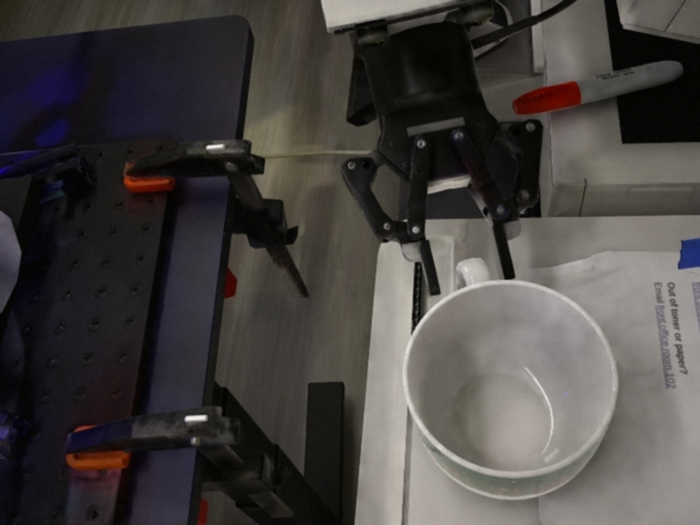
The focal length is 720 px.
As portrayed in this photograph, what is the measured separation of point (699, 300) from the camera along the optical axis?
508 millimetres

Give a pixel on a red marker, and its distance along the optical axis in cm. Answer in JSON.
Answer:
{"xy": [595, 89], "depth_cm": 57.9}

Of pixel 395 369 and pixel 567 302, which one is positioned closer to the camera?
pixel 567 302

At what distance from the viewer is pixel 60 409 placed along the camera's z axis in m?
0.471

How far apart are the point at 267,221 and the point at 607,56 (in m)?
0.321

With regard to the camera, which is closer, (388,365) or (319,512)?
(388,365)

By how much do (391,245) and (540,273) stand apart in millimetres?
121

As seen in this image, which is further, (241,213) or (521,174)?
(241,213)

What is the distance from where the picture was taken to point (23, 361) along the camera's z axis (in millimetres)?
494

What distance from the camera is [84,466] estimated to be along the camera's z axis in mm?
438

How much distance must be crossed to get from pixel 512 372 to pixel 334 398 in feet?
3.323

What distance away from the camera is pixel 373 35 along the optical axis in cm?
42.1

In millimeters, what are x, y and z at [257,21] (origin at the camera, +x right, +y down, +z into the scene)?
(-290, -755, 2261)

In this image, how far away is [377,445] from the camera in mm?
502

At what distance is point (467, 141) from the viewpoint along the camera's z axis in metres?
0.477

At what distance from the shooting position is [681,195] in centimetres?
55.5

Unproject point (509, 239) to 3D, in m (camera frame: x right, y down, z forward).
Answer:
(0.105, -0.015, 0.476)

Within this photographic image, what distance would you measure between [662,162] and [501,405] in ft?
0.758
